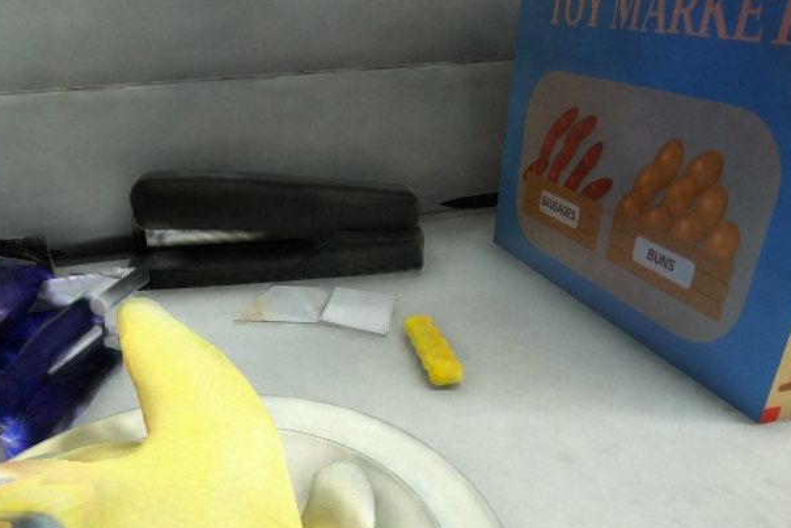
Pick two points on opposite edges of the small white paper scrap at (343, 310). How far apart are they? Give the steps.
True span ≈ 7.2 cm
Edges: (256, 300), (392, 316)
Apparent span = sqrt((392 - 256)^2 + (316 - 300)^2) = 137 px
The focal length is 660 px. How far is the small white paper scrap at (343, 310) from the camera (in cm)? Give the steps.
Distance from the camera = focal length * true span / apparent span = 660 * 7.2 / 137 = 34.7 cm
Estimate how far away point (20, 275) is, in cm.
25.7
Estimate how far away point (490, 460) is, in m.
0.22
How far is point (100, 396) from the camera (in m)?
0.27
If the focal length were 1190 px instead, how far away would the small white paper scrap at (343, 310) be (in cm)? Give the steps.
Distance from the camera = focal length * true span / apparent span = 1190 * 7.2 / 137 = 62.5 cm
